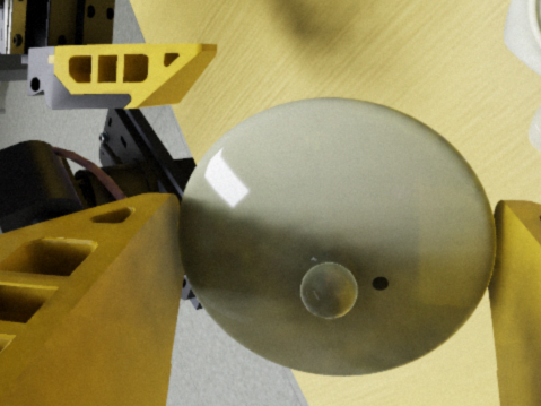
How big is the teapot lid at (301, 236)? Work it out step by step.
Actual size: about 5.1 cm
Edge pixels: (178, 236), (495, 236)
Size in pixels = 495 - 178 = 317 px
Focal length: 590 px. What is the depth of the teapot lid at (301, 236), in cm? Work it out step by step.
Distance from the camera = focal length * actual size / size in pixels = 590 * 5.1 / 317 = 9.5 cm
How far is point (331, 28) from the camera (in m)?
0.339
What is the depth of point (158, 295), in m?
0.086
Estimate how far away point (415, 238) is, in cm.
8.8
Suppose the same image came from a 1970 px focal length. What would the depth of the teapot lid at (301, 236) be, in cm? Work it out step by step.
Distance from the camera = focal length * actual size / size in pixels = 1970 * 5.1 / 317 = 31.7 cm
